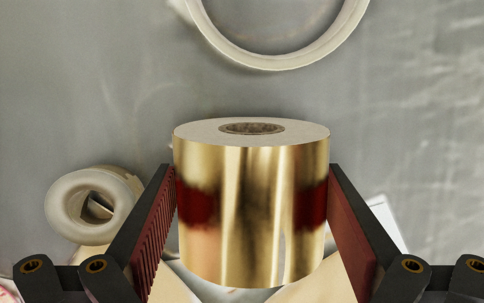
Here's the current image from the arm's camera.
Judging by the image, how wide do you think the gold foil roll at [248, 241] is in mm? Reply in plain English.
The span of the gold foil roll at [248, 241] from edge to edge is 67 millimetres.
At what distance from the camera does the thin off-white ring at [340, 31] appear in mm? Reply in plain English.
The thin off-white ring at [340, 31] has a depth from the camera of 167 millimetres.
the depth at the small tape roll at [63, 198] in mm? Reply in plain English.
The picture puts the small tape roll at [63, 198] at a depth of 180 millimetres.
